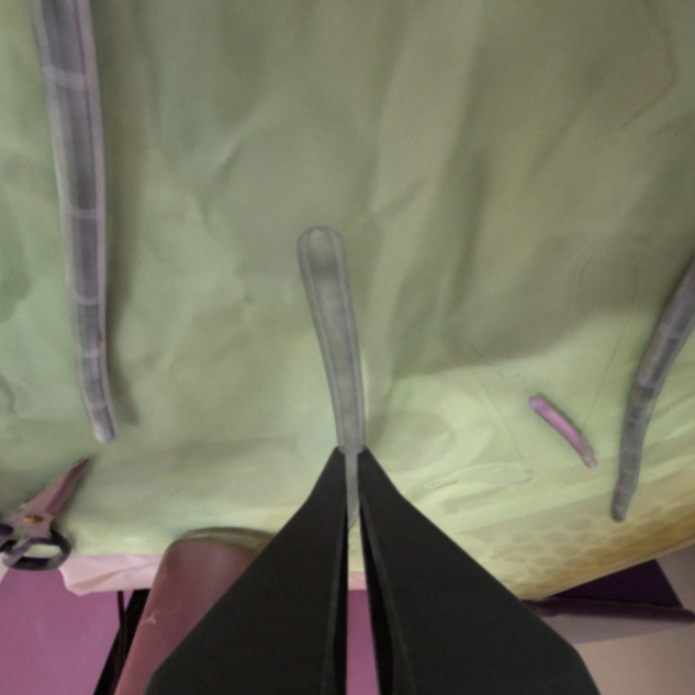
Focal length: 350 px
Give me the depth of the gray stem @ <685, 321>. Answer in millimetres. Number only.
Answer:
109
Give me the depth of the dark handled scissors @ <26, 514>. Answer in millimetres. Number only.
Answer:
200
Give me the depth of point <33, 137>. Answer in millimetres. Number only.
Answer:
77
